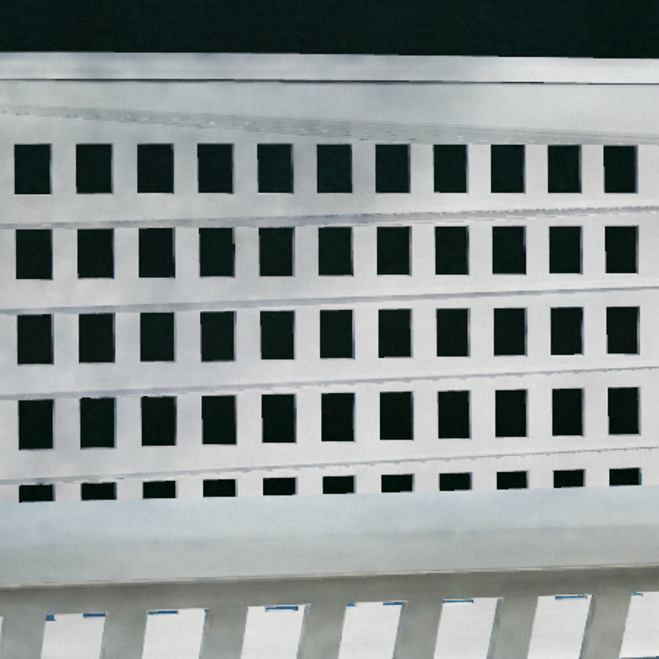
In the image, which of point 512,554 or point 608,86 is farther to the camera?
point 608,86

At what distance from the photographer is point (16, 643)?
364 mm

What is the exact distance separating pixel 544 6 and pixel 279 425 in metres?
0.10

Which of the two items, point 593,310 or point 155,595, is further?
point 593,310

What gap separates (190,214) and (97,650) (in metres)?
0.07

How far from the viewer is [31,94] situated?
1.965 feet

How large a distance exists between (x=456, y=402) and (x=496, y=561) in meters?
0.37

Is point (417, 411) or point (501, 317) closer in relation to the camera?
point (417, 411)

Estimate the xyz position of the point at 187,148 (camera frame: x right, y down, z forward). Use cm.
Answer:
(-2.4, -3.0, 60.9)

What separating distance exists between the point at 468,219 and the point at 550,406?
0.04 meters

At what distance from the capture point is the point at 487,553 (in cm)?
36.1

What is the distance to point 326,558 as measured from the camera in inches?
14.00

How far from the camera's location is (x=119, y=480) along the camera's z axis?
23.80 inches

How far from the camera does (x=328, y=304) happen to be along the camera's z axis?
61.6cm

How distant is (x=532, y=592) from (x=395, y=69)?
25.3cm

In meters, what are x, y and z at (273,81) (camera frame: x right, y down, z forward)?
(-0.010, -0.043, 0.625)

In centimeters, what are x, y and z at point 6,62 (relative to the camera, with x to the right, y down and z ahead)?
(-5.3, -4.4, 60.0)

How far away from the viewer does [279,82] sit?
626 mm

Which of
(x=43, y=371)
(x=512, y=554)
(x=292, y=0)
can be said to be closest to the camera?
(x=512, y=554)

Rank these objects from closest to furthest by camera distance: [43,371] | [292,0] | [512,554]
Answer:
[512,554] → [43,371] → [292,0]

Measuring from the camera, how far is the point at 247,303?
61.1 centimetres

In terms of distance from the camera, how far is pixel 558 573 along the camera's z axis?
37.9cm

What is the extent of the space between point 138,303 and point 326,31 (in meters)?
0.12
